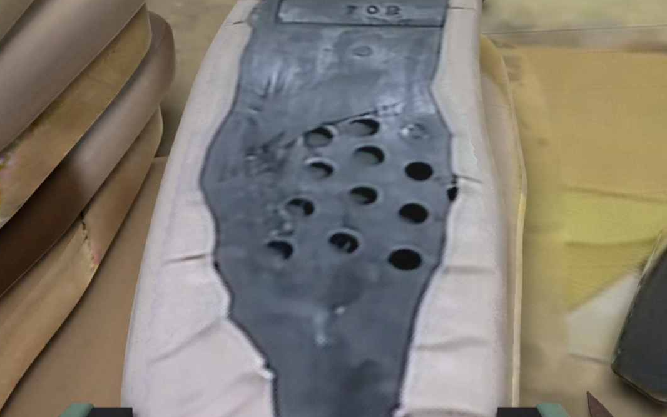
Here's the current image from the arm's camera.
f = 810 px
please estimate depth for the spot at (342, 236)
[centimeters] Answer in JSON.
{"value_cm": 19.0}
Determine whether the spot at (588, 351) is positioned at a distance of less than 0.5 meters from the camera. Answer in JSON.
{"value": true}
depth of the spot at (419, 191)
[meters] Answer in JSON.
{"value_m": 0.202}
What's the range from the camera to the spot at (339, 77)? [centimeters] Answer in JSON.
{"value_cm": 24.3}
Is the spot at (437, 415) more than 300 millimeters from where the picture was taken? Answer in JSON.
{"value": false}
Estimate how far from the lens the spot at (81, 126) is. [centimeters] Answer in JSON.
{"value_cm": 24.3}
